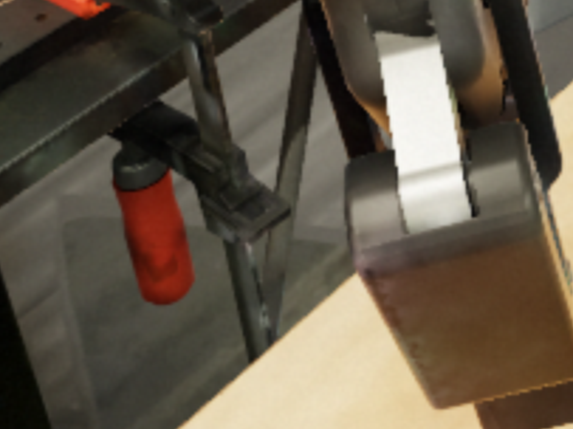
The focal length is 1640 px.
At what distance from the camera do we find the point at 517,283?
0.775 feet

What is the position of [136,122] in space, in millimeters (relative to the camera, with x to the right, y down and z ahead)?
(-66, -41, 747)

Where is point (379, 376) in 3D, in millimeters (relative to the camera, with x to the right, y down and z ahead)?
(35, 62, 626)

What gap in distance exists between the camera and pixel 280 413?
618 mm

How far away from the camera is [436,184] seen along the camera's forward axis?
22.8 cm

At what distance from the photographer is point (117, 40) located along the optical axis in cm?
72.4

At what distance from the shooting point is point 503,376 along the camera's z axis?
0.263 metres

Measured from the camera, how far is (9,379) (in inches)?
30.52

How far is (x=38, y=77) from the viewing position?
71.0cm

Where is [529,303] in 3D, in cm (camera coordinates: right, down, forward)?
(3.6, 1.3, 24.2)

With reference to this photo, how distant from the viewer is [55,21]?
71.9 centimetres

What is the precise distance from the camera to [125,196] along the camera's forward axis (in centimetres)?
78.1
